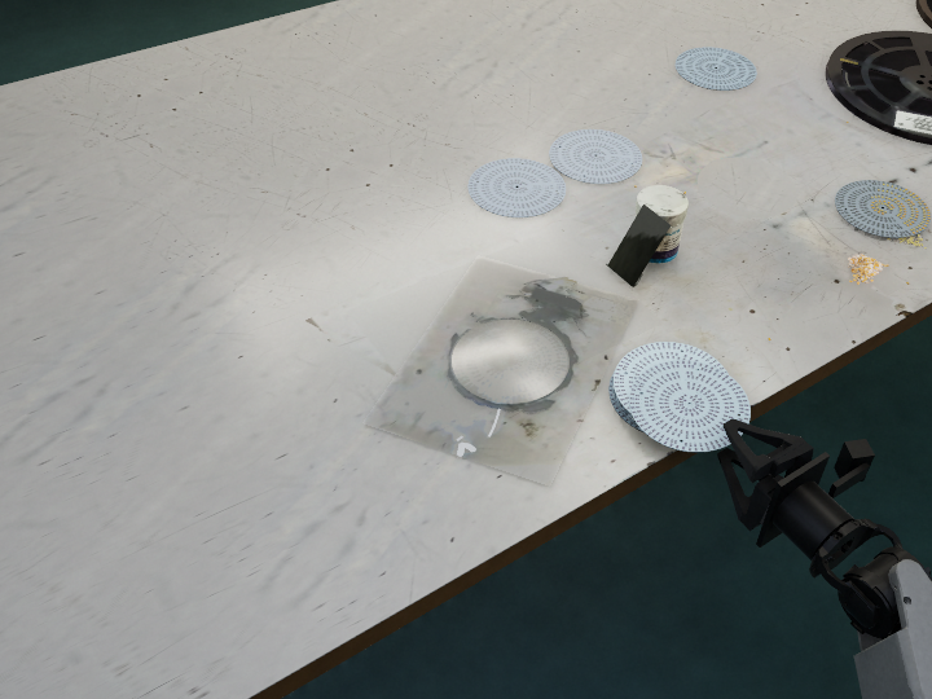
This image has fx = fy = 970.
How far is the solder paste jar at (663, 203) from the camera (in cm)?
117.5
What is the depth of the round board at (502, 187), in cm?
127.0
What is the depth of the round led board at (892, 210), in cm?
127.0
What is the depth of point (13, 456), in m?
0.929
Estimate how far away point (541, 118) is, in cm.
138.2
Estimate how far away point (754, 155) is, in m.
1.358
